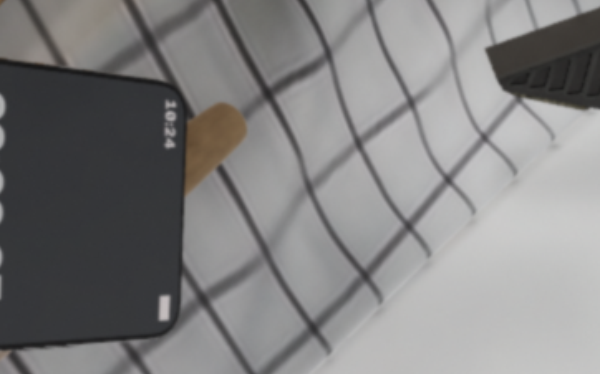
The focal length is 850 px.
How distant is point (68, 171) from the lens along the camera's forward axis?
8.65 inches

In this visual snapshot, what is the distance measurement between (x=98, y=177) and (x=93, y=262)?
0.076 ft

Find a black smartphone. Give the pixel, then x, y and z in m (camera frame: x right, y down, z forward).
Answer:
(27, 234), at (-0.070, 0.012, 0.211)

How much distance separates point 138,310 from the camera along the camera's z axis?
0.770 feet

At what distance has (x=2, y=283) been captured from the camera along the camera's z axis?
20.7cm

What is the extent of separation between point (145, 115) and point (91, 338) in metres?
0.064

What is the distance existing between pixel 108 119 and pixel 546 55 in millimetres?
114

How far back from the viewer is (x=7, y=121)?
0.208 metres

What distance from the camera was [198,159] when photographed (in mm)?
307

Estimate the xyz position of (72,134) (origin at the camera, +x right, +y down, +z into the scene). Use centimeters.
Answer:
(-6.0, -1.4, 22.0)

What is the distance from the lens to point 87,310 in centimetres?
22.3

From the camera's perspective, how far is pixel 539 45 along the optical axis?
23.6 centimetres

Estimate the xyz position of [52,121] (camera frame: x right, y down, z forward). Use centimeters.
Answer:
(-6.5, -1.7, 21.7)

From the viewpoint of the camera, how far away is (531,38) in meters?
0.244
